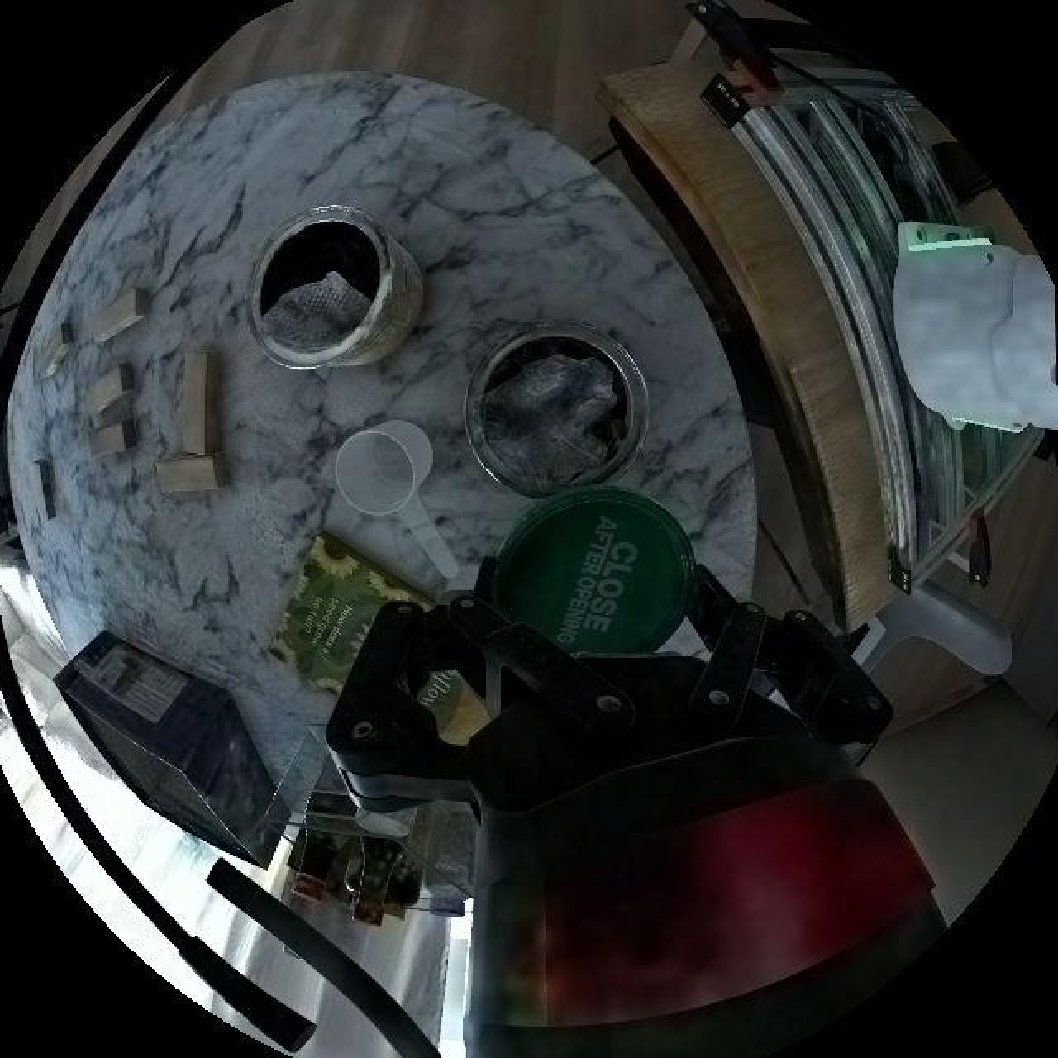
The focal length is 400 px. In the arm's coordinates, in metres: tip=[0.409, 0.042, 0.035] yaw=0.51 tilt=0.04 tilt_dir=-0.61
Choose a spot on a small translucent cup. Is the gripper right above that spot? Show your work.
Small translucent cup: pixel (379, 481)
Where the gripper would land: (571, 504)
Gap right in the picture: about -0.125 m
Gap up in the picture: about 0.012 m
Picture right, in the arm's axes = (cos(yaw), sin(yaw)) = (cos(0.51), sin(0.51)) = (0.873, 0.488)
Picture up, in the arm's axes = (-sin(yaw), cos(yaw)) = (-0.488, 0.873)
Move = gap right * picture right + gap up * picture up = -0.125 * (0.873, 0.488) + 0.012 * (-0.488, 0.873) = (-0.115, -0.051) m
Goal = tip + move = (0.409, 0.042) + (-0.115, -0.051) = (0.294, -0.009) m
Length of the move = sqrt((-0.115)^2 + (-0.051)^2) = 0.126 m
Lined up (within 0.02 m)? 0.126 >= 0.02, so no
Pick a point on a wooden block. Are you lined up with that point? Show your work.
Wooden block: pixel (118, 432)
Where the gripper would land: (571, 504)
Gap right in the picture: about -0.388 m
Gap up in the picture: about 0.062 m
Picture right, in the arm's axes = (cos(yaw), sin(yaw)) = (cos(0.51), sin(0.51)) = (0.873, 0.488)
Picture up, in the arm's axes = (-sin(yaw), cos(yaw)) = (-0.488, 0.873)
Move = gap right * picture right + gap up * picture up = -0.388 * (0.873, 0.488) + 0.062 * (-0.488, 0.873) = (-0.369, -0.135) m
Goal = tip + move = (0.409, 0.042) + (-0.369, -0.135) = (0.040, -0.093) m
Length of the move = sqrt((-0.369)^2 + (-0.135)^2) = 0.393 m
Lined up (within 0.02 m)? 0.393 >= 0.02, so no
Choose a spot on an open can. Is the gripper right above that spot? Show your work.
Open can: pixel (321, 262)
Where the gripper would land: (571, 504)
Gap right in the picture: about -0.152 m
Gap up in the picture: about 0.150 m
Picture right, in the arm's axes = (cos(yaw), sin(yaw)) = (cos(0.51), sin(0.51)) = (0.873, 0.488)
Picture up, in the arm's axes = (-sin(yaw), cos(yaw)) = (-0.488, 0.873)
Move = gap right * picture right + gap up * picture up = -0.152 * (0.873, 0.488) + 0.150 * (-0.488, 0.873) = (-0.206, 0.057) m
Goal = tip + move = (0.409, 0.042) + (-0.206, 0.057) = (0.203, 0.099) m
Length of the move = sqrt((-0.206)^2 + 0.057^2) = 0.214 m
Lined up (within 0.02 m)? 0.214 >= 0.02, so no
